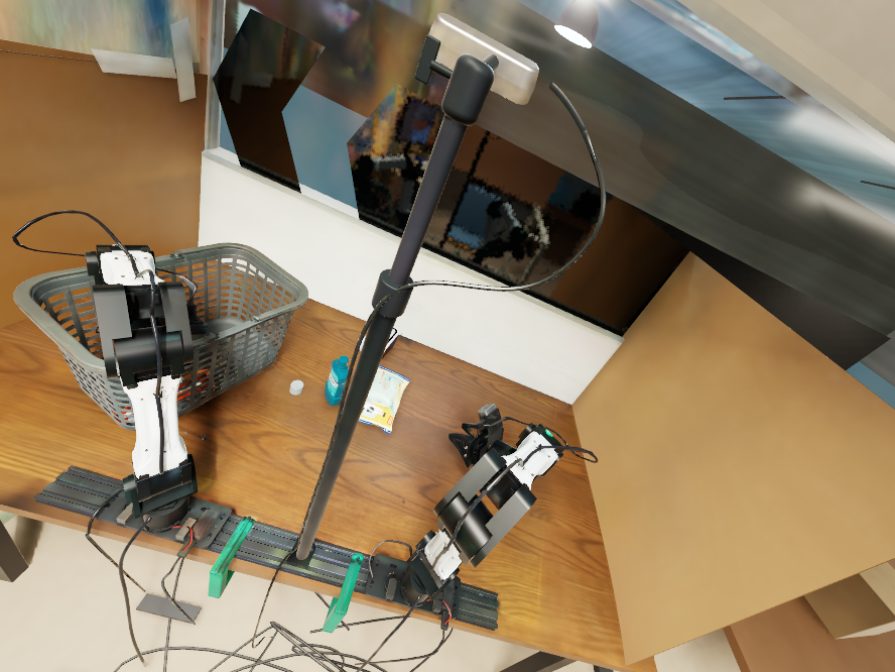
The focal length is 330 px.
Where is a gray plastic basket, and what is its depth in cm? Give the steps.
Position in the image: (244, 356)
Edge pixels: (226, 242), (246, 380)
Span in pixels = sqrt((246 - 226)**2 + (380 - 242)**2) = 139 px
True span ~ 37.7 cm
Distance = focal length * true span / span in pixels = 330 * 37.7 / 139 = 89.5 cm
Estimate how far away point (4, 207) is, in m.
0.687
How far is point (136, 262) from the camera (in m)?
0.543
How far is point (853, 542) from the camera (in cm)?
51.1
